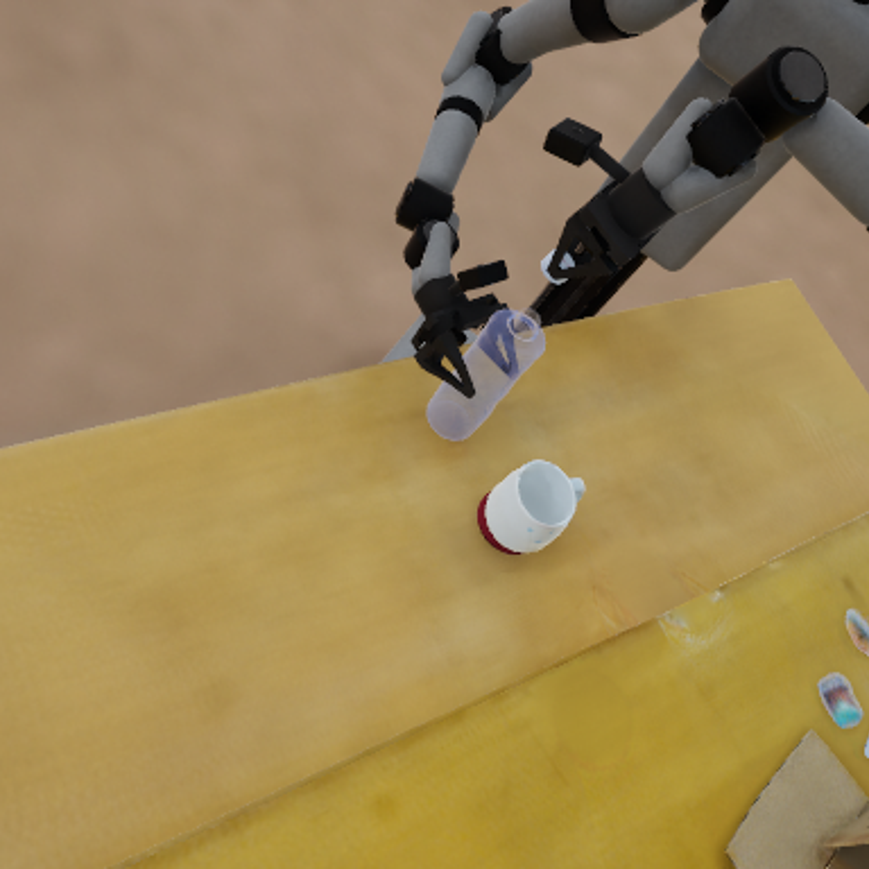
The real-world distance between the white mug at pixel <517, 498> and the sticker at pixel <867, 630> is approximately 54.9 centimeters.
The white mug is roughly 11.4 centimeters across.
